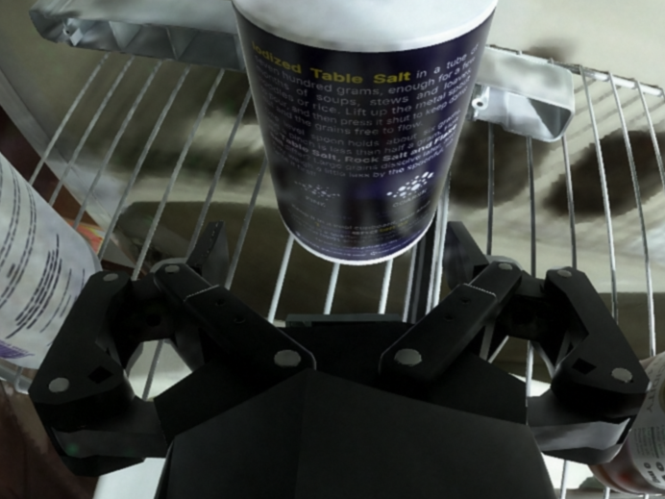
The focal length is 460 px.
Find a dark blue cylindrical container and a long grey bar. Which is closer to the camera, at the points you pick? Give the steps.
Dark blue cylindrical container: pixel (390, 56), depth ≈ 11.2 cm
Long grey bar: pixel (182, 35), depth ≈ 30.1 cm
Depths: 11.2 < 30.1
Closer to the camera: dark blue cylindrical container
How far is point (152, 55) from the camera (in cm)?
30.9
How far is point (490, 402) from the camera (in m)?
0.087
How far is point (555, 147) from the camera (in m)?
0.425
